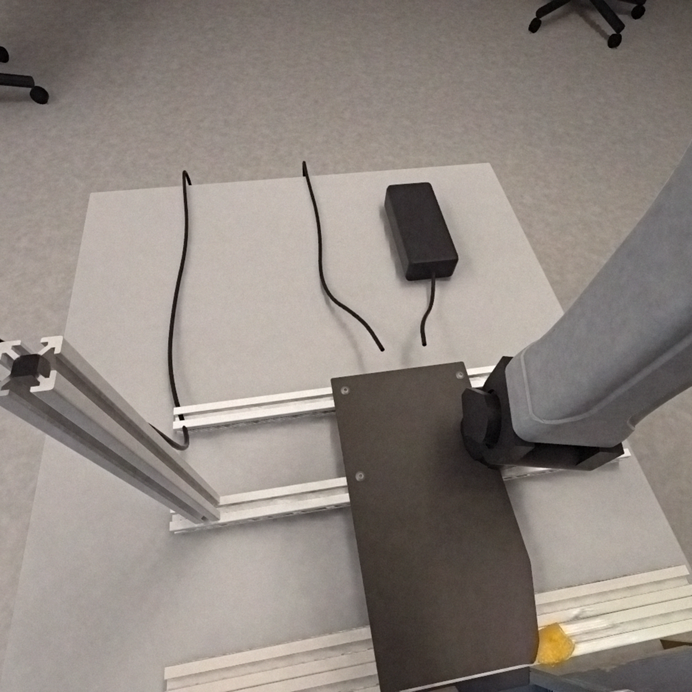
the spot at (15, 444) observed depth = 39.6 inches
real distance the spot at (570, 394) to the power supply box at (426, 251) = 11.7 inches
the power supply box at (426, 251) range from camera = 19.2 inches
dist the spot at (532, 647) to the spot at (308, 128) = 66.9 inches
the spot at (532, 647) depth (from camera) = 12.4 inches
the spot at (563, 363) depth = 9.1 inches
